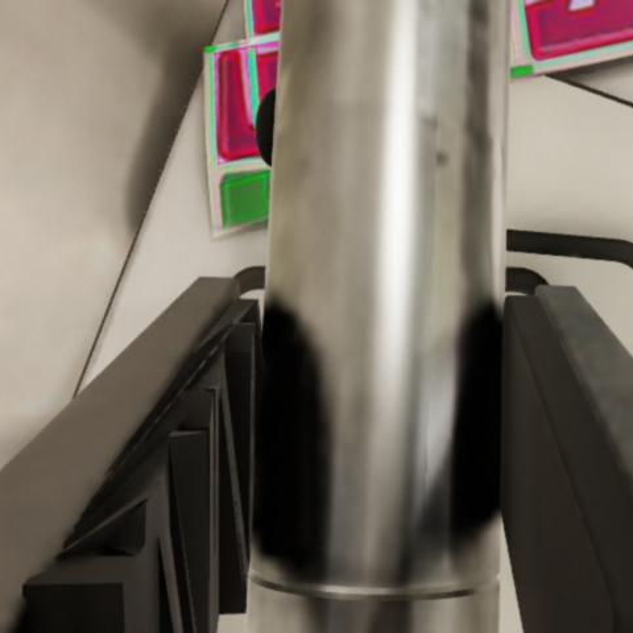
Operator: Give the two-axis move, ignoring depth, that centers the gripper on the wipe sachets @ (224, 110). (in centimetres) Don't use digits.
Robot: four centimetres to the left / one centimetre up
Operator: how much further does the gripper need to advance to be level with the wipe sachets @ (224, 110)
(in centimetres) Don't use digits.
Robot: thirteen centimetres
